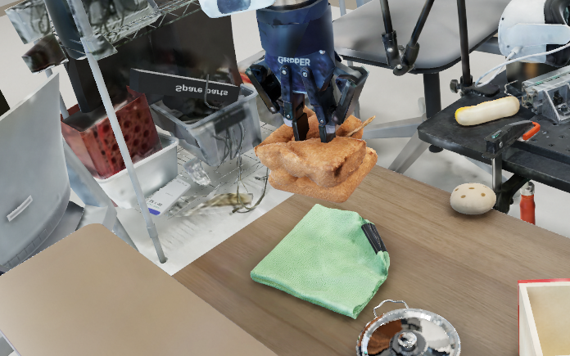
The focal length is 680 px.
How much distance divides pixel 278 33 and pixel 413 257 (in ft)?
1.064

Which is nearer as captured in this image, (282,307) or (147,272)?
(147,272)

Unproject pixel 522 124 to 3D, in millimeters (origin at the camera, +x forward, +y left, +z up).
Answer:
(937, -328, 73)

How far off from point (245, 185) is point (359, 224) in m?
1.541

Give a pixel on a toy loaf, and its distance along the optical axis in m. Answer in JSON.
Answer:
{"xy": [464, 115], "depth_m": 1.016}

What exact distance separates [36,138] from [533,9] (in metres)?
0.902

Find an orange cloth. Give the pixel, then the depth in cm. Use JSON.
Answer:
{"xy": [315, 159], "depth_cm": 71.0}

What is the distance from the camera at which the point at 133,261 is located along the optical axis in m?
0.686

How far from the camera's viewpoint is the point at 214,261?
0.872 m

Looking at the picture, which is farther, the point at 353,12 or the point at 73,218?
the point at 353,12

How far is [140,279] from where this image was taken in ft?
2.165

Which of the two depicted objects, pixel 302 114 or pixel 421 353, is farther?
pixel 302 114

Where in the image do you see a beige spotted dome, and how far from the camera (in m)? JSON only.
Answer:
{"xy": [468, 194], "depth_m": 0.844}

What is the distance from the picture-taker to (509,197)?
96.9 cm

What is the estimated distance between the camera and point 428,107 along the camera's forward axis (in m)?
2.147

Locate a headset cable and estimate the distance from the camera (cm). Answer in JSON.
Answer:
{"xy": [512, 52], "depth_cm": 99.0}

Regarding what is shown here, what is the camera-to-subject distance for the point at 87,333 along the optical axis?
2.003 feet

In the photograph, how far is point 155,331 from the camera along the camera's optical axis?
59.5cm

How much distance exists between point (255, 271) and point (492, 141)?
35.8cm

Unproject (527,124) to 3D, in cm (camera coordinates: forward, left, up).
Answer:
(94.5, -33.7, 7.4)

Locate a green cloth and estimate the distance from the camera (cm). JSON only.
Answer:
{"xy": [333, 262], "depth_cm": 81.4}

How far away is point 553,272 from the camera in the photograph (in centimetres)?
74.5
